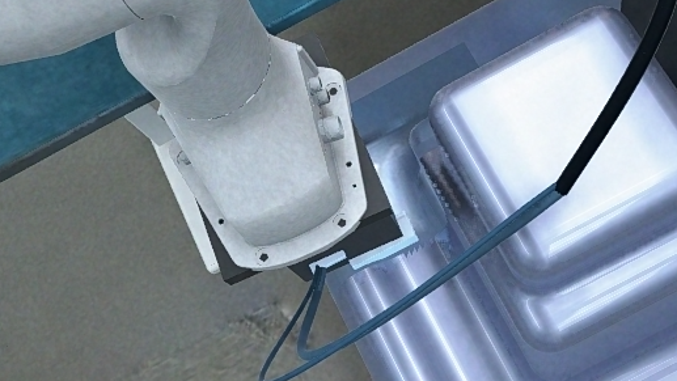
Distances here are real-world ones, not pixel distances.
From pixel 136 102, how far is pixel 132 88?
1.7 cm

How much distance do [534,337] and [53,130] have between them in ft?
1.761

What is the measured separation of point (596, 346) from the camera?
101.7 cm

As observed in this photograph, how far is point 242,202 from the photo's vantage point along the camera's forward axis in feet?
2.877

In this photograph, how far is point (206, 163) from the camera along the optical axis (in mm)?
874

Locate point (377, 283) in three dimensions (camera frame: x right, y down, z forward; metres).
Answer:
(0.050, 0.118, 1.266)

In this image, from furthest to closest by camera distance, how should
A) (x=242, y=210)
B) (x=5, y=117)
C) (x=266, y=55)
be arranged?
(x=5, y=117) → (x=242, y=210) → (x=266, y=55)

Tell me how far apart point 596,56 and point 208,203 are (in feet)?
1.269

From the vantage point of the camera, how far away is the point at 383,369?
124.4 centimetres

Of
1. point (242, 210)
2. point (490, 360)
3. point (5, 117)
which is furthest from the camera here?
point (490, 360)

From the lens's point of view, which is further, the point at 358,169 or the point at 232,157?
the point at 358,169

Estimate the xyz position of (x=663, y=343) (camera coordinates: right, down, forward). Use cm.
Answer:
(38.1, 18.0, 117.4)

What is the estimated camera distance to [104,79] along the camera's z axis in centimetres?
104.9

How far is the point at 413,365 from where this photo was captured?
4.015 ft

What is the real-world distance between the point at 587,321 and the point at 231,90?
392 millimetres

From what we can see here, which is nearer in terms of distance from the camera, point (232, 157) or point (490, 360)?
point (232, 157)

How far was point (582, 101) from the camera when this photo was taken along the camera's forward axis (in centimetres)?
89.4

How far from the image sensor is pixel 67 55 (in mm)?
1068

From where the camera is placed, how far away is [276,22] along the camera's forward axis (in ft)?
3.374

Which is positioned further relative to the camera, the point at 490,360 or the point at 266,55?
the point at 490,360

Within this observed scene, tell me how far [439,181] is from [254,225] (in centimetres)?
24.8

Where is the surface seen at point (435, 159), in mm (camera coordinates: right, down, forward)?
(106, -35, 1092)

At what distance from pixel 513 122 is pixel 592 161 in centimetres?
7.8
